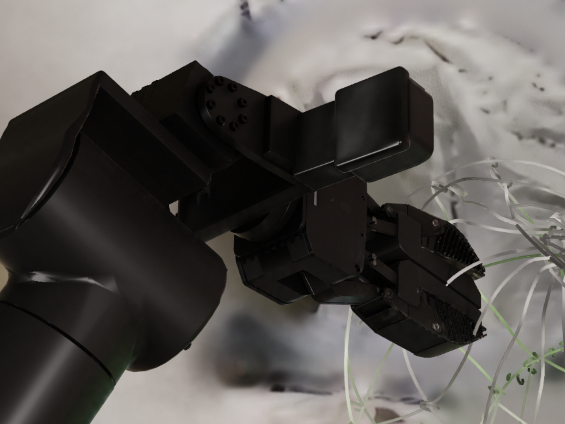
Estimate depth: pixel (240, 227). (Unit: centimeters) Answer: around 142 cm
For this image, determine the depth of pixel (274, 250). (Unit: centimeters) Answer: around 142 cm
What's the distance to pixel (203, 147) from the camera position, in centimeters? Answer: around 135 cm
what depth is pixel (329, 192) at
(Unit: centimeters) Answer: around 143 cm
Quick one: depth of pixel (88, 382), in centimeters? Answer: around 128 cm
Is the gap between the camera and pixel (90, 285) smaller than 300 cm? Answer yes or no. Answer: yes
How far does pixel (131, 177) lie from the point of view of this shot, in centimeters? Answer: around 131 cm
